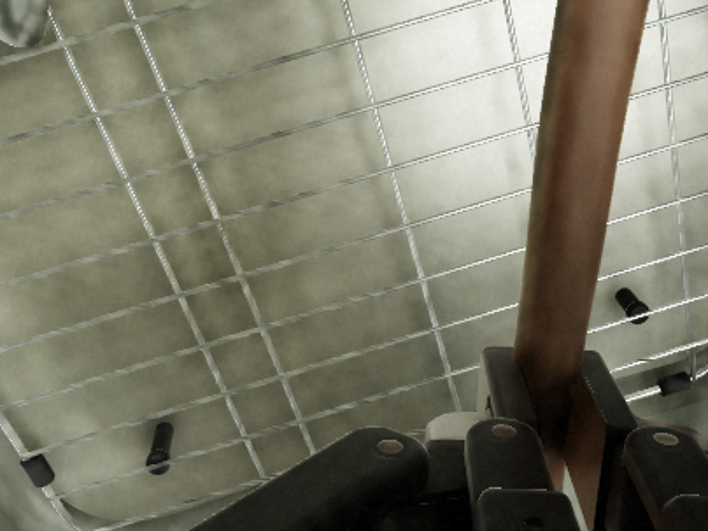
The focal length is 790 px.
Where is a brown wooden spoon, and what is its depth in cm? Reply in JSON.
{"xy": [607, 7], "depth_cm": 12.7}
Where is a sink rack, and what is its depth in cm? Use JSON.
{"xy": [39, 472], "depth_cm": 36.4}
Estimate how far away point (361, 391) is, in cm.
40.7
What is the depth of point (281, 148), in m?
0.34
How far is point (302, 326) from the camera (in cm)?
38.5
